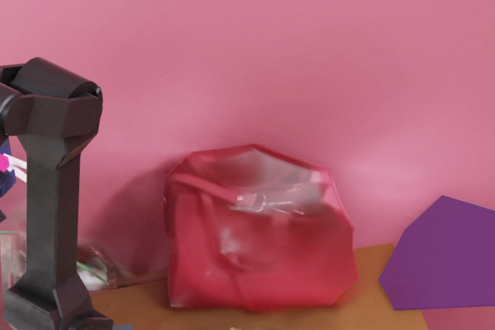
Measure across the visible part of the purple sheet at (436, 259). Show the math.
Actual size ≈ 14.8 cm
Endpoints: (436, 200), (436, 308)
Size in pixels = 308 − 200 = 108 px
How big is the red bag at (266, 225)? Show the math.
Actual size ≈ 24.7 cm
Endpoints: (165, 232), (350, 220)
Size in pixels = √((350 − 165)² + (232 − 220)²) = 185 px
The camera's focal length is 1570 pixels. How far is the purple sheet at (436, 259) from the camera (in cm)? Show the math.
Depth = focal length × actual size / size in pixels = 1570 × 14.8 / 108 = 215.1 cm
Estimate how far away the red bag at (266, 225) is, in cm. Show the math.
Depth = focal length × actual size / size in pixels = 1570 × 24.7 / 185 = 209.6 cm
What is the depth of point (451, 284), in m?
2.077
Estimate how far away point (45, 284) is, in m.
1.531
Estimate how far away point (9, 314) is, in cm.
156.5
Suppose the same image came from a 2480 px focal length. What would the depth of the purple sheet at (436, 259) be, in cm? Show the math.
Depth = focal length × actual size / size in pixels = 2480 × 14.8 / 108 = 339.9 cm
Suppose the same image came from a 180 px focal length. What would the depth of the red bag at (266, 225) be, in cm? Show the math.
Depth = focal length × actual size / size in pixels = 180 × 24.7 / 185 = 24.0 cm
